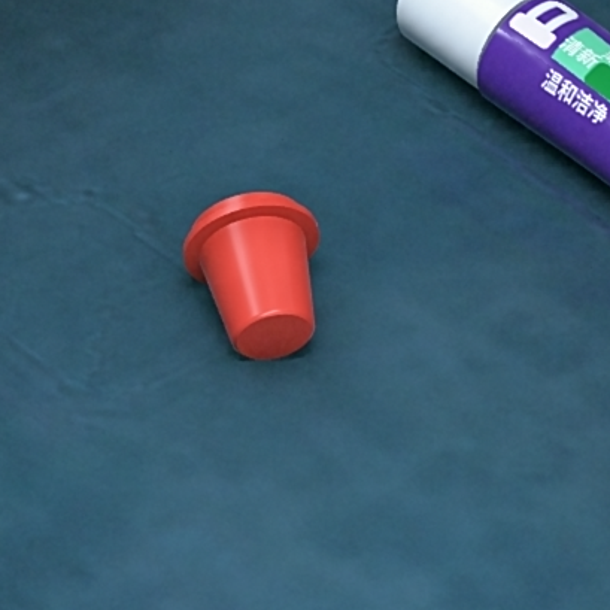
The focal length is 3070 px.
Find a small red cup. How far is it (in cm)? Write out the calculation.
Location: (239, 270)
Endpoints: (245, 356), (253, 192)
Size in the image = sqrt((253 - 245)^2 + (356 - 192)^2) = 164 px
Physical size ≈ 4.0 cm
Distance = focal length * physical size / size in the image = 3070 * 4.0 / 164 = 74.9 cm
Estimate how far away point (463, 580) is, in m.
0.690
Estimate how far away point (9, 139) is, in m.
0.797
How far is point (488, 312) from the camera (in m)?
0.763
